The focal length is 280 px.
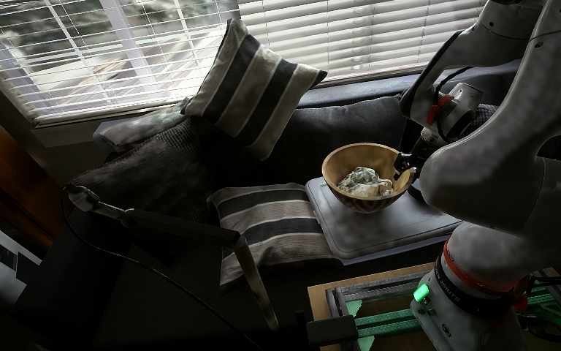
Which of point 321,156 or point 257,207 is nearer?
point 257,207

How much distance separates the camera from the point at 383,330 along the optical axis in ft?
1.950

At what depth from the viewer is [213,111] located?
109.7 centimetres

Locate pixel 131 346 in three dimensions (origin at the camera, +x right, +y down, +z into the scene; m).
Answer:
(-0.518, 0.594, 0.968)

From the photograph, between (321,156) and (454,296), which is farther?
(321,156)

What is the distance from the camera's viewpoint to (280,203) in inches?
44.49

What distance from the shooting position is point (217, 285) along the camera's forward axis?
1.073 metres

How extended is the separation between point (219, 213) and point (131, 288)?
0.465 m

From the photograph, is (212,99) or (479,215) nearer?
(479,215)

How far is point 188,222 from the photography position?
0.467 meters

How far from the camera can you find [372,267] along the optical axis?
3.415ft

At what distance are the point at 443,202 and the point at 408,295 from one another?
383 mm

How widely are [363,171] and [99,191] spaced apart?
1018 mm

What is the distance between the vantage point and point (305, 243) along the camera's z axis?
100.1 cm

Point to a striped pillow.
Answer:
(242,81)

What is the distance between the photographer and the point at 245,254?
433 mm

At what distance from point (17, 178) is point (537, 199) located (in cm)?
190.8

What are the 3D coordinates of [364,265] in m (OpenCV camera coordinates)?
(0.316, 0.341, 1.050)
